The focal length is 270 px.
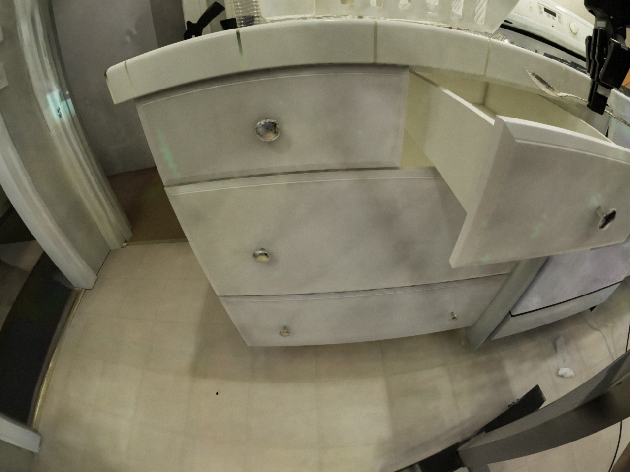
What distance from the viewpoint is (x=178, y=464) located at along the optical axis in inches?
22.73

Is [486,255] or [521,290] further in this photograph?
[521,290]

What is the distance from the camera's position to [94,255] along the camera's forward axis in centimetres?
117.2

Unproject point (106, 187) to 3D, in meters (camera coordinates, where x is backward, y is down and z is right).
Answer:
(-1.156, -0.262, -1.129)

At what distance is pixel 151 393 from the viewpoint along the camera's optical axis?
29.79 inches

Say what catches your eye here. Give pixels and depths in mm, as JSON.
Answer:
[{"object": "metallic utensil", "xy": [538, 78], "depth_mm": 223}, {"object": "counter drawer", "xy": [434, 314], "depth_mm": 699}, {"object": "broiler drawer", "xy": [529, 320], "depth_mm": 647}]

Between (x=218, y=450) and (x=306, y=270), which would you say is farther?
(x=218, y=450)

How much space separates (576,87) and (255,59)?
1.644 ft

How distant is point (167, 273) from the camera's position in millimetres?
1175

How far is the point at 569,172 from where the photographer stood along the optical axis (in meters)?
0.162

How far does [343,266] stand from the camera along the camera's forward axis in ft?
1.752

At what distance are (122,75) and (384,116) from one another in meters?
0.357

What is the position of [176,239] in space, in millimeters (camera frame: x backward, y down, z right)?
(-1342, 20, -748)

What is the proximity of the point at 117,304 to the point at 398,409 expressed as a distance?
127.6 cm

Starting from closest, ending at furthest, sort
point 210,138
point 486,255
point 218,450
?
point 486,255
point 210,138
point 218,450

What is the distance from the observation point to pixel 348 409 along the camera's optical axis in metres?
0.734

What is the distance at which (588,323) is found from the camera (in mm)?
776

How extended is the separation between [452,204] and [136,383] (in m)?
1.163
